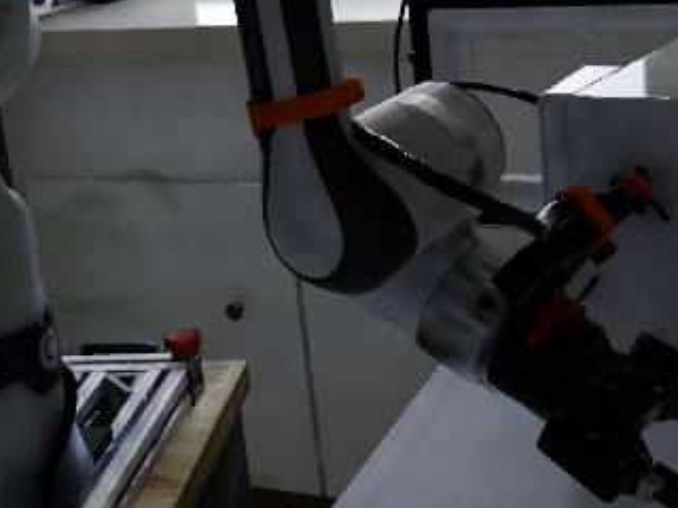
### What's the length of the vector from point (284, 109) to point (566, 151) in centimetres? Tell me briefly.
They're about 25.8 cm apart.

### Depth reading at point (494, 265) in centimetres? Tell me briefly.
The camera is 84.3 cm from point (494, 265).

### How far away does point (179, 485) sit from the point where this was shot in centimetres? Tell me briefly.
I'd say 104.2 cm.

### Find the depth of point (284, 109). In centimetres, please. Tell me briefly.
The depth is 74.1 cm.

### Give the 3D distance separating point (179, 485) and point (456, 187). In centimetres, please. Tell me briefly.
Close to 45.5 cm.

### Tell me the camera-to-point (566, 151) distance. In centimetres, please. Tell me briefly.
Maybe 90.8 cm.

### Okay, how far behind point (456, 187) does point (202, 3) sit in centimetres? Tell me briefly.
Point (202, 3) sits 166.2 cm further back.

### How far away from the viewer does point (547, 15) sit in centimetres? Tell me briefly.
I'd say 140.5 cm.

